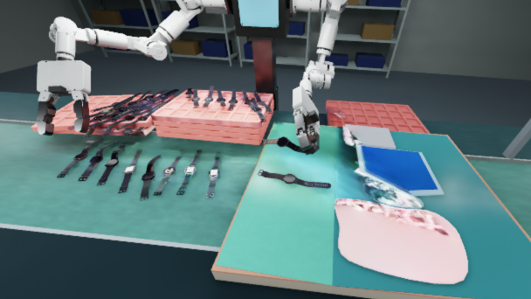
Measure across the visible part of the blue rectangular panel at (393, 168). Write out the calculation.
True size ≈ 22.7 cm
Endpoints: (365, 165), (429, 172)
Size in pixels = √((429 − 365)² + (172 − 165)²) = 64 px
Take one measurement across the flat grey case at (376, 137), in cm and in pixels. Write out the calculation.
True size ≈ 18.8 cm
Endpoints: (349, 134), (392, 139)
Size in pixels = √((392 − 349)² + (139 − 134)²) = 43 px
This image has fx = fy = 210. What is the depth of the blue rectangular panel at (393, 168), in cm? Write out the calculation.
Distance = focal length × true size / size in pixels = 210 × 22.7 / 64 = 74.5 cm
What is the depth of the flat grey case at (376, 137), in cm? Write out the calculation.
Distance = focal length × true size / size in pixels = 210 × 18.8 / 43 = 91.8 cm
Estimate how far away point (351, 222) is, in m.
0.57
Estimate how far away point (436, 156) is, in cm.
83.0
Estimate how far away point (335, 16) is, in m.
1.13
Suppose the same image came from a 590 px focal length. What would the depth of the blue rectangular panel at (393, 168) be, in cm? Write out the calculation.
Distance = focal length × true size / size in pixels = 590 × 22.7 / 64 = 209.3 cm
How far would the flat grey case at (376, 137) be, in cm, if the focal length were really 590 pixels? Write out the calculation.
Distance = focal length × true size / size in pixels = 590 × 18.8 / 43 = 258.0 cm
